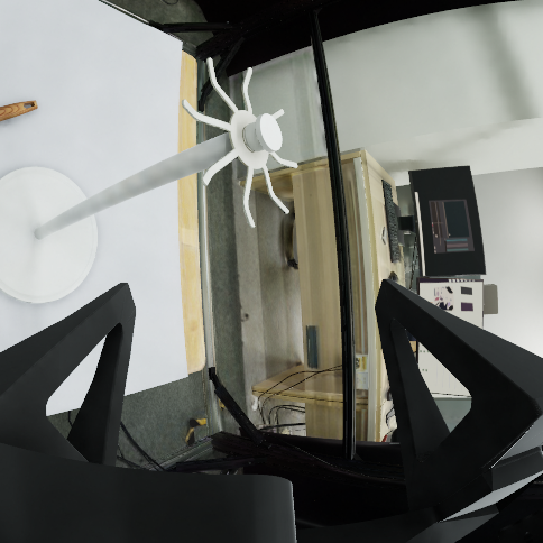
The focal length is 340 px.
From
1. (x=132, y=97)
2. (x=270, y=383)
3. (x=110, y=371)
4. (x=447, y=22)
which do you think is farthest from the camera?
(x=270, y=383)

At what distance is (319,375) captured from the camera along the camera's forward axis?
1653mm

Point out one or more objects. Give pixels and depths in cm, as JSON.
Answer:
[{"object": "white utensil stand", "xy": [44, 218], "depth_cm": 43.7}]

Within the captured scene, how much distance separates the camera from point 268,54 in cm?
165.2

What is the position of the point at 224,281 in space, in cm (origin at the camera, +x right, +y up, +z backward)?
(-23.4, -4.8, -171.0)

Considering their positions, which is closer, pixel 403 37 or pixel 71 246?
pixel 71 246

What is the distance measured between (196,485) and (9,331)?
1.667ft

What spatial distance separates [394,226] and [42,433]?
1824 millimetres

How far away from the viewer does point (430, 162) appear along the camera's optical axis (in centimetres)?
165.2

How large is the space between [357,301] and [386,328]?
1488 mm

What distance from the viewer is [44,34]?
1.354 feet

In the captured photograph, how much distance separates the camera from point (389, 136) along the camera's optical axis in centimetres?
139.2

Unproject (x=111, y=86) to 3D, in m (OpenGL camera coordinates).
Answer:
(-0.308, 0.360, -0.549)

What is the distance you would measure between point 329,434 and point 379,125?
1.530 m

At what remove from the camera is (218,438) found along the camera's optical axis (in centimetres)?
146.6

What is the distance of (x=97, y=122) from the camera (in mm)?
526

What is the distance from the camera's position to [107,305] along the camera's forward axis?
9.3 cm

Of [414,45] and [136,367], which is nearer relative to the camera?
[136,367]
